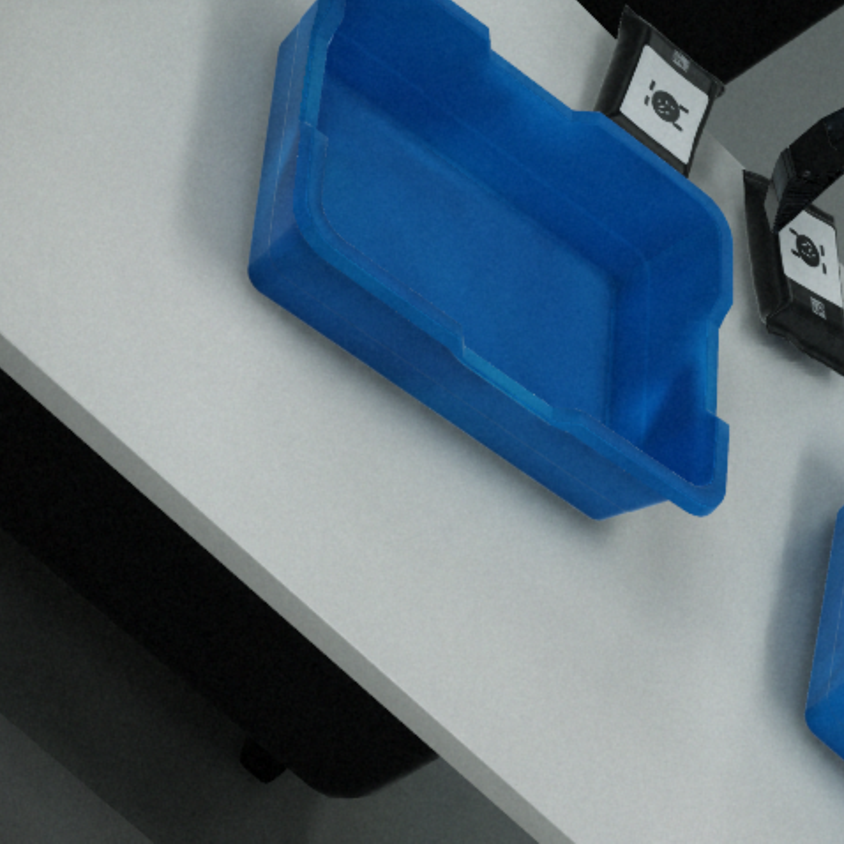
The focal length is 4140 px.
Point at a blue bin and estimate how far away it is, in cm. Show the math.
Location: (456, 186)
Edges: (272, 89), (716, 393)
Apparent size = √((716 − 272)² + (393 − 89)²) = 538 px
True size ≈ 31.2 cm
Distance from the camera = focal length × true size / apparent size = 4140 × 31.2 / 538 = 240.1 cm
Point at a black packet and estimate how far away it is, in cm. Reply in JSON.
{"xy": [818, 316], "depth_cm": 257.4}
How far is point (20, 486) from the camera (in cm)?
298.5
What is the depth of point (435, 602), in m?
2.21
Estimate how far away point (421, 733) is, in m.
2.17
